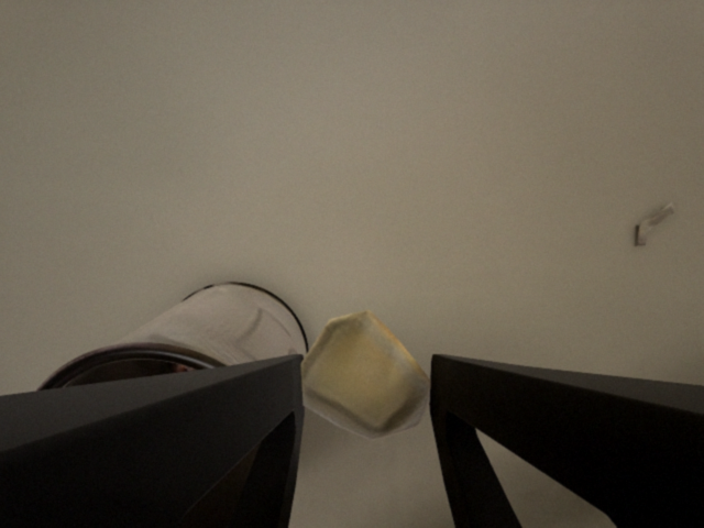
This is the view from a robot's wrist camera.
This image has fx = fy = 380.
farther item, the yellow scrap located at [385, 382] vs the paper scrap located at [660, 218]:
The paper scrap
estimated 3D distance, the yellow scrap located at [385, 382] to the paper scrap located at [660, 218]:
21 cm
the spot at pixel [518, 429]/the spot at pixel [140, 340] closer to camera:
The spot at pixel [518, 429]
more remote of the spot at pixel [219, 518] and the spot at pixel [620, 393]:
The spot at pixel [219, 518]
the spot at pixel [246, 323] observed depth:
16 cm
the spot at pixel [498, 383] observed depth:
5 cm
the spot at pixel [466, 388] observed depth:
6 cm
